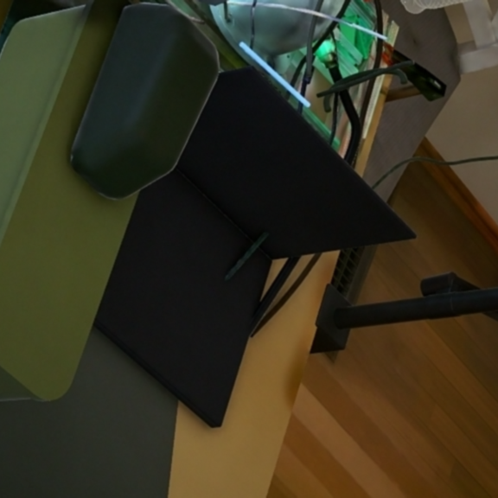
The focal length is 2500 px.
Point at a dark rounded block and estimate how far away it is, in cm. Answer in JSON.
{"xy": [158, 108], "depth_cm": 245.6}
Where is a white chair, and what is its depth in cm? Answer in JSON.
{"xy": [483, 48], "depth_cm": 372.3}
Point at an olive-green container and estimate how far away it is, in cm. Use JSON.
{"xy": [9, 195], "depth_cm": 243.7}
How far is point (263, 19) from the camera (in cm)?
280.0
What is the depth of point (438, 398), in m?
4.446
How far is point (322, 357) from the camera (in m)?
4.207
